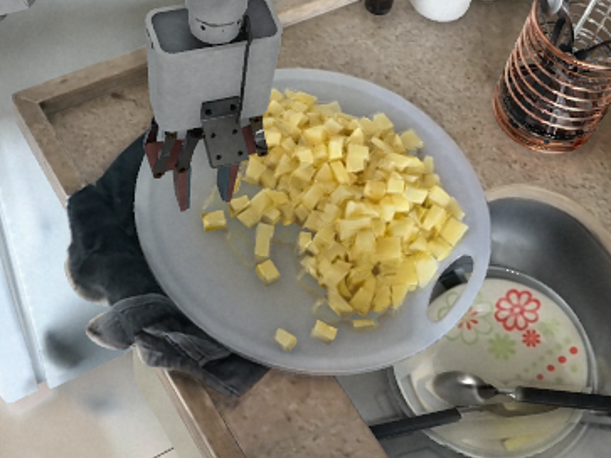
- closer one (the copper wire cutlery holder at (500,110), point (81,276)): point (81,276)
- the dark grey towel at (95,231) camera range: 817mm
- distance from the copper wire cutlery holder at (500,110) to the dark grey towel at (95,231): 420mm
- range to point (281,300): 821mm
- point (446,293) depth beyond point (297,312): 174mm
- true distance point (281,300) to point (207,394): 111mm
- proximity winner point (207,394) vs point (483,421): point (207,394)
